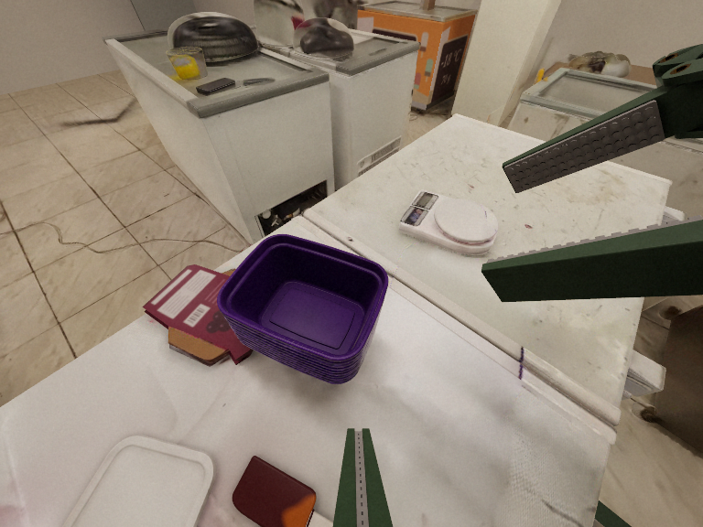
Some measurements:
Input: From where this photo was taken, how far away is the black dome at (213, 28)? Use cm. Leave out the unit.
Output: 118.7
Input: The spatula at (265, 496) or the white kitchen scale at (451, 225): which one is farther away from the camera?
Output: white kitchen scale
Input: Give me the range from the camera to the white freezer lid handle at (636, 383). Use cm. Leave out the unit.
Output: 38.1
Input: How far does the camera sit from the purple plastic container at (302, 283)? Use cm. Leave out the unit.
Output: 36.8
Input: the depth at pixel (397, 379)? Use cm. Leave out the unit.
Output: 35.6
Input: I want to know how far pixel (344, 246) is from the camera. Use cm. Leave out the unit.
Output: 50.8
